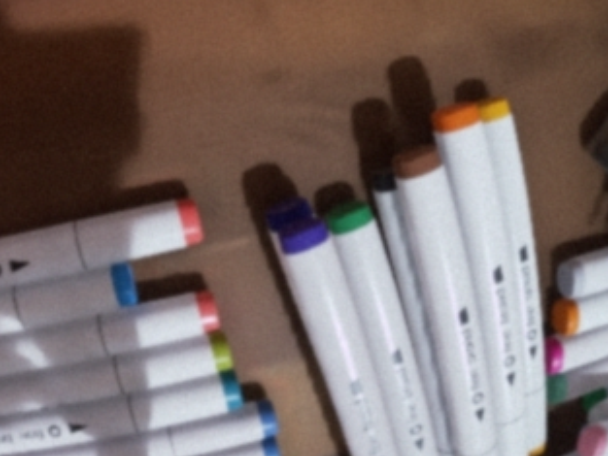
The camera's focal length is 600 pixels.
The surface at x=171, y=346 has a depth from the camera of 185 millimetres.
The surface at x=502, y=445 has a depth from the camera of 211 millimetres.
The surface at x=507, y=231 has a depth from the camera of 203 millimetres.
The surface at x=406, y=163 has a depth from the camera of 173 millimetres.
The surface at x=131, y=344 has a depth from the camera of 177 millimetres.
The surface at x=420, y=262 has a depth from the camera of 186 millimetres.
